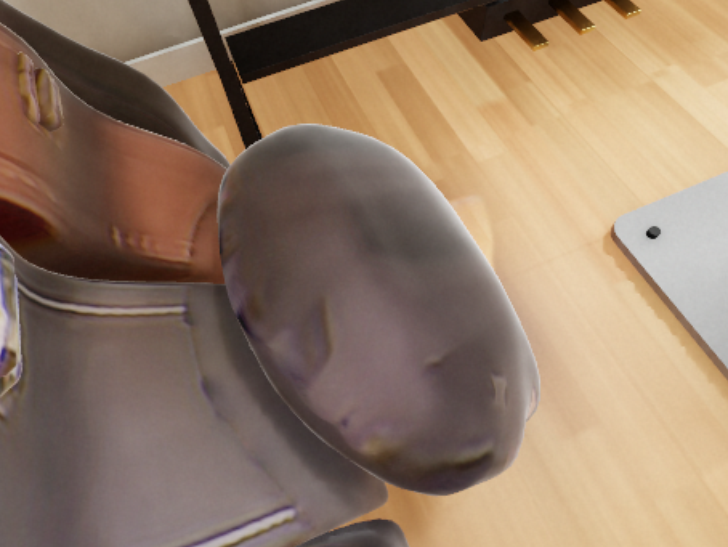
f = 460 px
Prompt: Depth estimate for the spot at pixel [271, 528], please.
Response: 257 mm

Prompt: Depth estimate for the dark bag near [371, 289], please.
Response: 271 mm

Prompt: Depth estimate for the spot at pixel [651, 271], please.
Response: 649 mm

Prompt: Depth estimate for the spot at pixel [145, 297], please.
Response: 292 mm

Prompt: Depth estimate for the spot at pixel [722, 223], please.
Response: 676 mm

